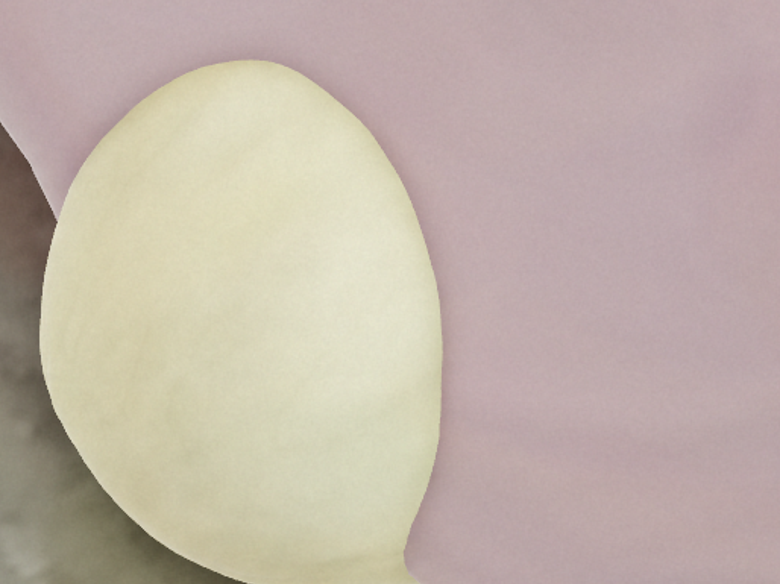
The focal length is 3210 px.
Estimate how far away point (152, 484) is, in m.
0.32
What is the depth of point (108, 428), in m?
0.32
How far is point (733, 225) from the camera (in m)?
0.27
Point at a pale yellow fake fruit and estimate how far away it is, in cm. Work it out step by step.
Pixel: (240, 328)
Edges: (226, 576), (260, 60)
Span in the image = √((260 − 226)² + (576 − 60)²) = 517 px
True span ≈ 5.2 cm
Distance = focal length × true span / span in the image = 3210 × 5.2 / 517 = 32.3 cm
